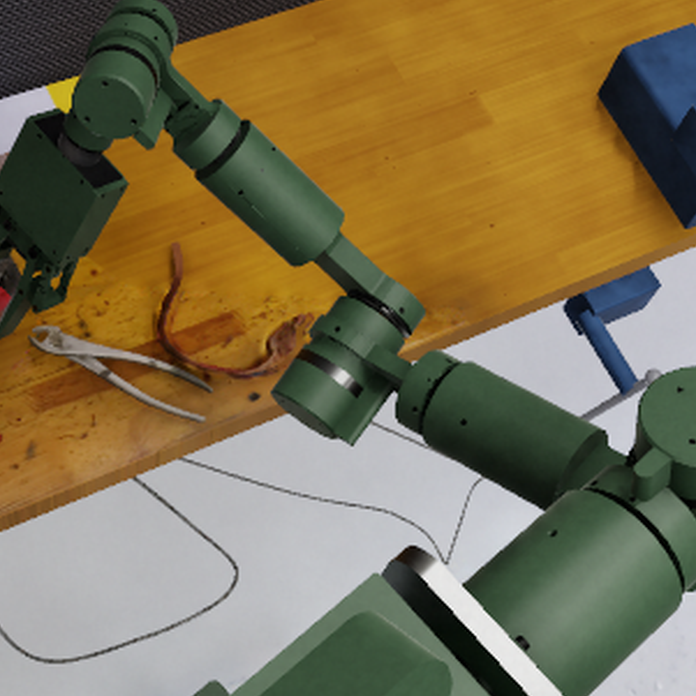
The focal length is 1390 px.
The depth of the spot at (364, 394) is 114 centimeters.
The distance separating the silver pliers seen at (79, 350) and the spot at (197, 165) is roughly 33 centimeters.
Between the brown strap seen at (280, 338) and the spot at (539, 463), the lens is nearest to the spot at (539, 463).
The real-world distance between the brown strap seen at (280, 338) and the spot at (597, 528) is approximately 55 centimeters.
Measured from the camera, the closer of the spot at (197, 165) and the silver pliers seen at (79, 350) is the spot at (197, 165).
